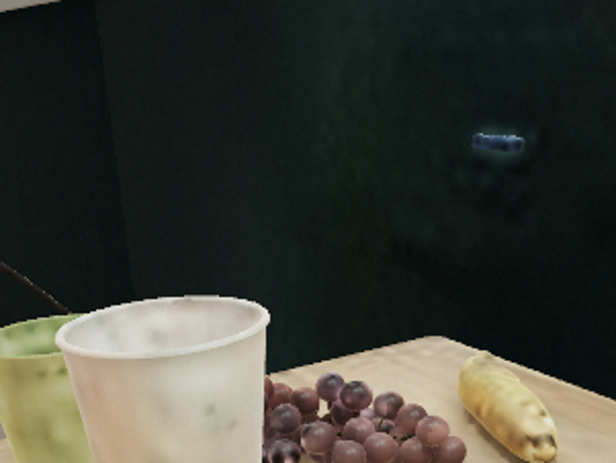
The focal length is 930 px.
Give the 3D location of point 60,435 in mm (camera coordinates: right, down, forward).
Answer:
(-126, 105, 488)

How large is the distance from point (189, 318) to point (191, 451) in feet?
0.27

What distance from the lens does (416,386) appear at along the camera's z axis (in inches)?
24.14

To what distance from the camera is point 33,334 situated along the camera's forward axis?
542mm

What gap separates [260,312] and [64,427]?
14.7 centimetres

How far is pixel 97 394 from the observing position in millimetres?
371

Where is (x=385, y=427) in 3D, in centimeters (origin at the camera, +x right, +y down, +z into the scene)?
(4.3, 10.9, 51.2)

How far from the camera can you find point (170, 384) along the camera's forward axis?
0.36 meters

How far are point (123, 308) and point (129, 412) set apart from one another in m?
0.08

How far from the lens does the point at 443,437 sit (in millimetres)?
476

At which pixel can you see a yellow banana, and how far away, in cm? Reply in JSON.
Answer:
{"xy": [484, 394], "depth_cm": 51.6}

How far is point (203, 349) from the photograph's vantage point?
361mm

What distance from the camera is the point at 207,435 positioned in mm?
373

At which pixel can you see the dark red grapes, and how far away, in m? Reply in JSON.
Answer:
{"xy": [285, 418], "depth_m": 0.499}

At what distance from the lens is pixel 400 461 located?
1.632ft
